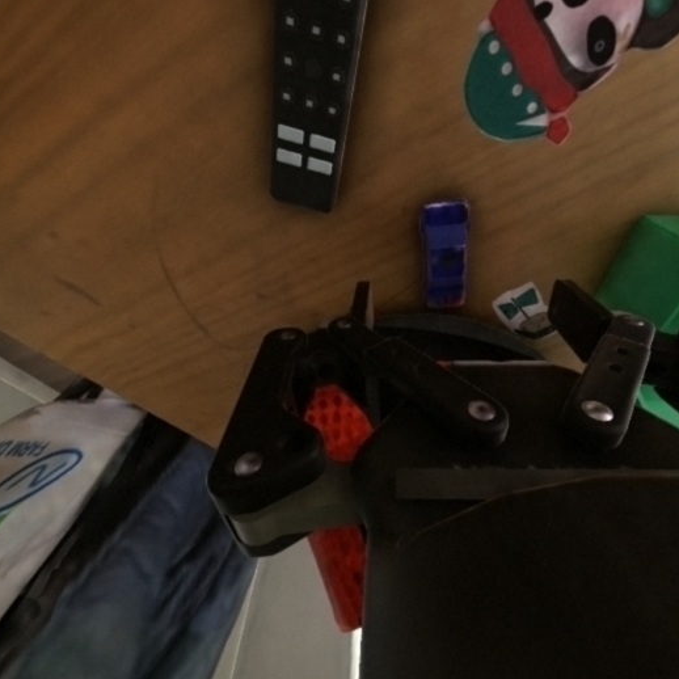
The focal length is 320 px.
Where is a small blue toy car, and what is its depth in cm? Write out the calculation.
Location: (452, 224)
Opposite edges: (423, 252), (466, 252)
Size in pixels = 466 − 423 = 43 px
Real size ≈ 2.4 cm
Depth = focal length × real size / size in pixels = 320 × 2.4 / 43 = 17.9 cm
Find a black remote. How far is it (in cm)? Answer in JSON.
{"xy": [313, 135], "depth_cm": 14.2}
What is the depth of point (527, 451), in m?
0.070
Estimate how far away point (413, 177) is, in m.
0.170
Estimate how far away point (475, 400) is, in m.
0.074
